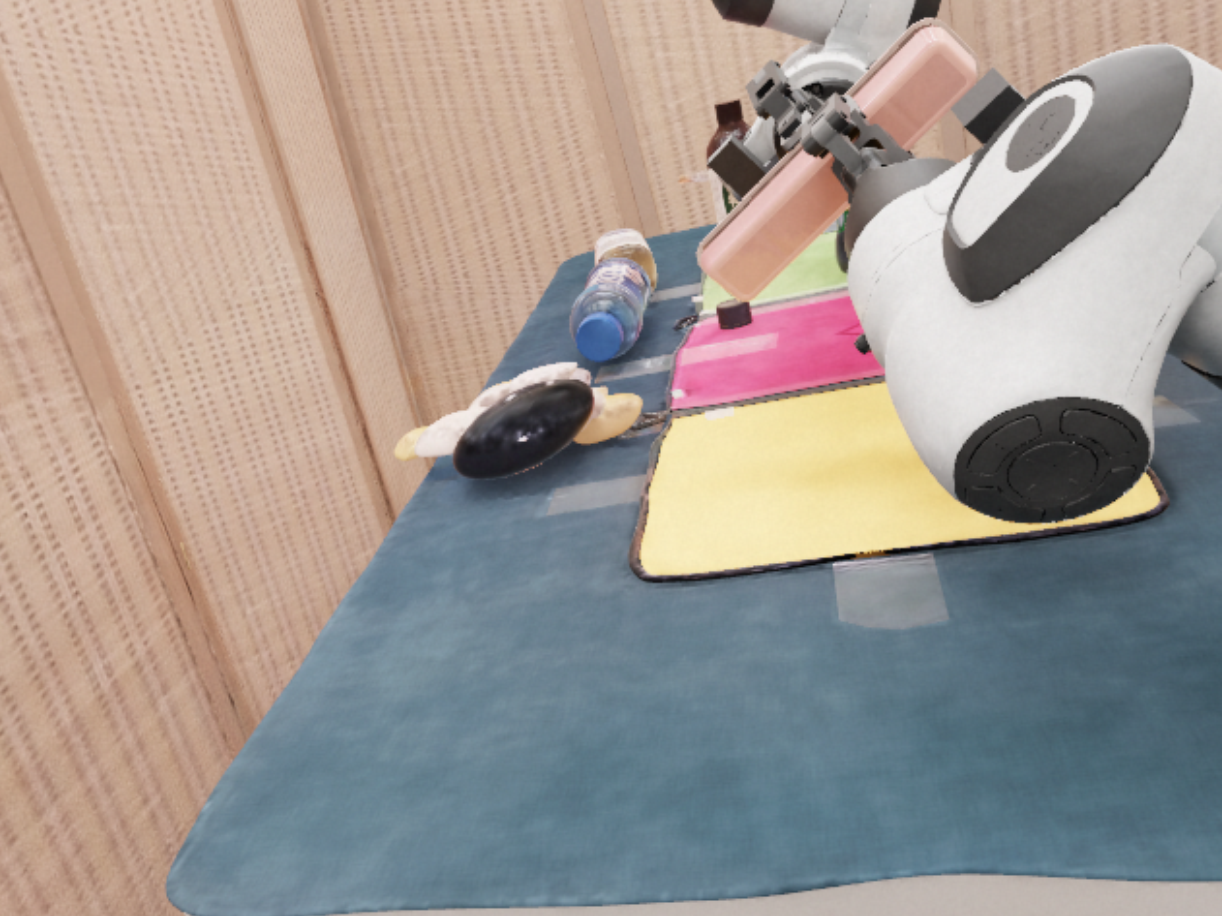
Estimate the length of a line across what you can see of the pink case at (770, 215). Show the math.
Physical size ~ 5.4 cm
Edges: (748, 193), (804, 249)
Size in the image = sqrt((804 - 748)**2 + (249 - 193)**2) = 79 px
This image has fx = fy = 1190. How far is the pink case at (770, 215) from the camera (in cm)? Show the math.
Depth = focal length * physical size / size in the image = 1190 * 5.4 / 79 = 81.3 cm
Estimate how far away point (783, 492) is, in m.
0.756
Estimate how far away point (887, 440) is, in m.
0.793
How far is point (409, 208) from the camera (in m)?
2.163
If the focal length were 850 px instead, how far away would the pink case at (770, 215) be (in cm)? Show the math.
Depth = focal length * physical size / size in the image = 850 * 5.4 / 79 = 58.1 cm
